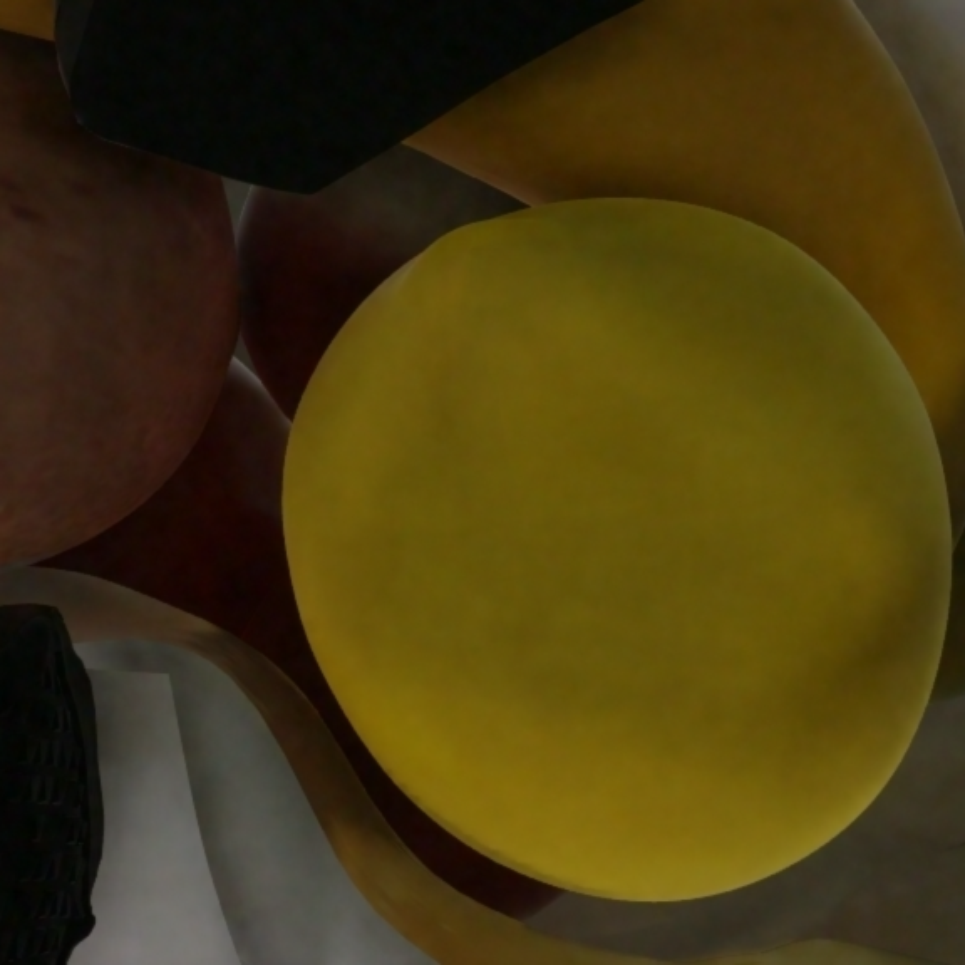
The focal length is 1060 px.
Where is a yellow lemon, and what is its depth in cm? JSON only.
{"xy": [644, 414], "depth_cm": 7.6}
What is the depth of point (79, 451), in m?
0.096
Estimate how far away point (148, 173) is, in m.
0.096
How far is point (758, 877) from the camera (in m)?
0.104
